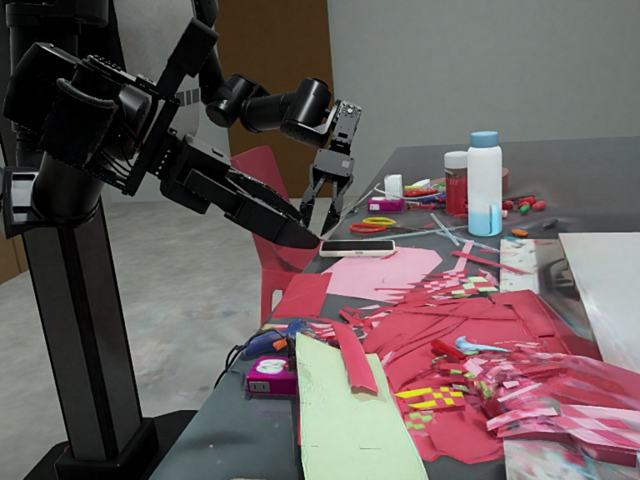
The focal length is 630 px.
For this photo, is point <462, 281> or the red paper strip @ <355, 353> closer to the camera?
The red paper strip @ <355, 353>
how far between the red paper strip @ <355, 353> and point <313, 438>
No need to be exact. Write numbers in words.
Twenty-one centimetres
Can you estimate how far the stacked paper @ <482, 311> is from point <462, 281>? No need to be exact. Write numbers in words.
Eighteen centimetres
Which is nearer in depth, point <305, 195> or the stacked paper @ <482, 311>?
The stacked paper @ <482, 311>
